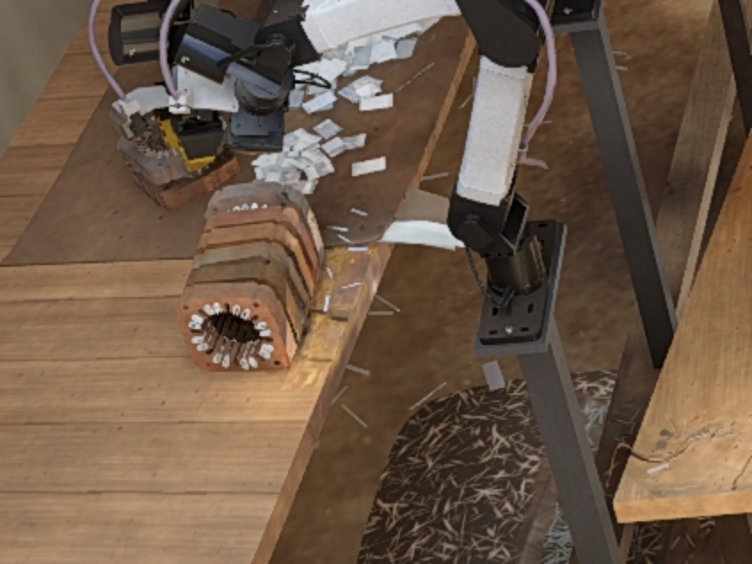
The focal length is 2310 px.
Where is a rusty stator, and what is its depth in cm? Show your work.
Location: (272, 330)
Edges: (181, 329), (289, 325)
Span in pixels = √((289 − 181)² + (329 − 325)²) = 108 px
Physical span ≈ 12.5 cm
Distance = focal length × physical span / span in pixels = 2310 × 12.5 / 108 = 267.4 cm
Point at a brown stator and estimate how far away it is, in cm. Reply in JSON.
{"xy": [265, 194], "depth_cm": 269.3}
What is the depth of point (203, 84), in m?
2.578
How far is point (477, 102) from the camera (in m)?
2.422
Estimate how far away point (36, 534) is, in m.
2.532
